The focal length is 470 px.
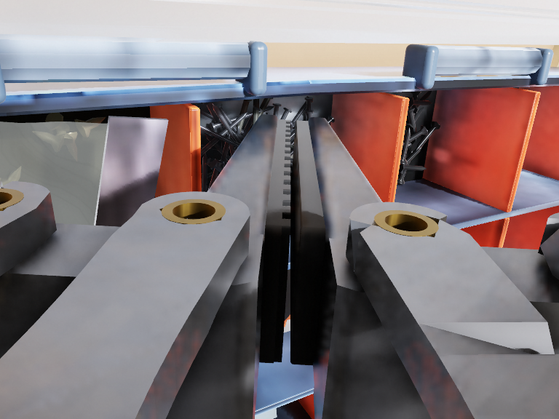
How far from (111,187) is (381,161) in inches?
3.03

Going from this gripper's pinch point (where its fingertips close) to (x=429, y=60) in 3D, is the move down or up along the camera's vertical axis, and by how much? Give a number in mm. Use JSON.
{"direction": "up", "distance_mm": 27}

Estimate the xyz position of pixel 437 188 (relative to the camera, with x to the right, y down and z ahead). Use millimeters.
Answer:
(64, -8, 190)

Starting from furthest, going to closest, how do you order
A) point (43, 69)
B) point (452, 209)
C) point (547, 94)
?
point (547, 94), point (452, 209), point (43, 69)

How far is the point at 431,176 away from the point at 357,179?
13.8cm

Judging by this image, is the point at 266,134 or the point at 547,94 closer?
the point at 266,134

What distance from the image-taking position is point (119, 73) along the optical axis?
8.7cm

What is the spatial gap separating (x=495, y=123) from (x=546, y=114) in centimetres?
6.0

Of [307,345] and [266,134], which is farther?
[266,134]

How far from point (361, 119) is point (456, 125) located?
0.060m

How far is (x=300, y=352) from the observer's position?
0.061m

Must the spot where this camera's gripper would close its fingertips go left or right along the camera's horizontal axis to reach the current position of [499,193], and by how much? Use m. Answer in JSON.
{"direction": "right", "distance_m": 0.077}

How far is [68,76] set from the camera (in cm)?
8.3

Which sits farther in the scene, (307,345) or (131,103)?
(131,103)

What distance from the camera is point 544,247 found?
1.84 inches

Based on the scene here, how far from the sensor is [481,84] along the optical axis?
137 millimetres

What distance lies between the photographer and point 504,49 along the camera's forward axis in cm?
13.6

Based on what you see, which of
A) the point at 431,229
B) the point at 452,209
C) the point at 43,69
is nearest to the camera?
the point at 431,229

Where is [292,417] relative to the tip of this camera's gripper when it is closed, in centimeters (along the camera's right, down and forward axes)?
(0.3, 10.1, 8.6)

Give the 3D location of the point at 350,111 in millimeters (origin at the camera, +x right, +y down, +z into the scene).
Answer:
(22, -31, 146)

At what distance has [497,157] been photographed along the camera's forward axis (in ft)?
0.552

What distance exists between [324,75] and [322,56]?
4.9cm

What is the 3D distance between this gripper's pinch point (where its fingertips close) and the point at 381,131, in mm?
35

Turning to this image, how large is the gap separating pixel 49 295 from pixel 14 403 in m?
0.021

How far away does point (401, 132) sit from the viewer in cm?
12.9

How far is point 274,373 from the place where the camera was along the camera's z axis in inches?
6.15

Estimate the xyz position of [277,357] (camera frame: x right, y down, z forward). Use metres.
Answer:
(0.000, 0.020, 0.063)
